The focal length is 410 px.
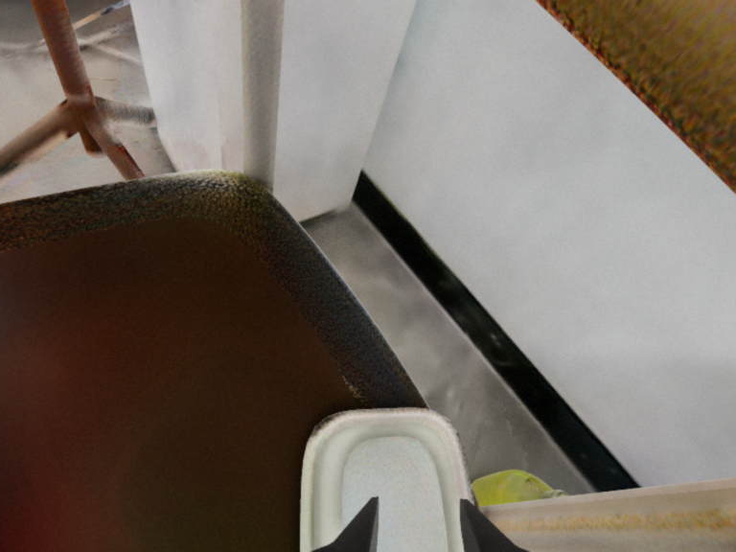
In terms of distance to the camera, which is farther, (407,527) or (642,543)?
(407,527)

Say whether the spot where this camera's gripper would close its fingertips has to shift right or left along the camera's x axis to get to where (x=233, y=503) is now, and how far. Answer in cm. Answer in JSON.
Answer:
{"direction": "left", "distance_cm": 8.7}

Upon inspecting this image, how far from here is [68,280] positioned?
0.904 ft

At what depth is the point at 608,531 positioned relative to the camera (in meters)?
0.168

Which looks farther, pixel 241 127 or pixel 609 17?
pixel 241 127

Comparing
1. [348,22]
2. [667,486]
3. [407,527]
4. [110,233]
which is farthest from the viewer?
[348,22]

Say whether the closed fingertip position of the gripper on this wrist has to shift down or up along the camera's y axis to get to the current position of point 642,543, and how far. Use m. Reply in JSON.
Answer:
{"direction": "down", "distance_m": 0.048}

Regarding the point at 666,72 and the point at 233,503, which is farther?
the point at 233,503

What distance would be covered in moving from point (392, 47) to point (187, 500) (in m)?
0.586

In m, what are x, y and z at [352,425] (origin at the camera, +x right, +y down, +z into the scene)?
(-0.009, 0.097, 0.266)

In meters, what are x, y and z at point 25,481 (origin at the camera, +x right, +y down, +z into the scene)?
(-0.169, 0.102, 0.221)

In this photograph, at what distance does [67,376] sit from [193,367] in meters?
0.063

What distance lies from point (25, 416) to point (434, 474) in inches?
8.92

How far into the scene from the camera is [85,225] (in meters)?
0.297

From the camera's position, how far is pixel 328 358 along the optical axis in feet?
0.950

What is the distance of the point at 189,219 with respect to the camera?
1.044 feet

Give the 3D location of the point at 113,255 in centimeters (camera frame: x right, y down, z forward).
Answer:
(-16.8, -1.4, 29.1)

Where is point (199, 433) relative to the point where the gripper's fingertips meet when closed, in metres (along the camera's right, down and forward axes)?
(-0.110, 0.032, 0.143)

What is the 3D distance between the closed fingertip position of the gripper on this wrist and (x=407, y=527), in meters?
0.142

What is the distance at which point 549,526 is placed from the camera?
0.203 meters

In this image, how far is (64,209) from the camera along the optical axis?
301 mm

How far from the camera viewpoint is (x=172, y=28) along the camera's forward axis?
1.723ft

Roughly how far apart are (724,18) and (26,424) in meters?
0.349

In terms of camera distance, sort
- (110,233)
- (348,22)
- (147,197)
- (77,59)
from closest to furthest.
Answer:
(110,233) < (147,197) < (348,22) < (77,59)

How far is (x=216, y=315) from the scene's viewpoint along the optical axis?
11.27 inches

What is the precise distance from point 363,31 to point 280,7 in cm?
32.6

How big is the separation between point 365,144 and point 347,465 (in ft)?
1.999
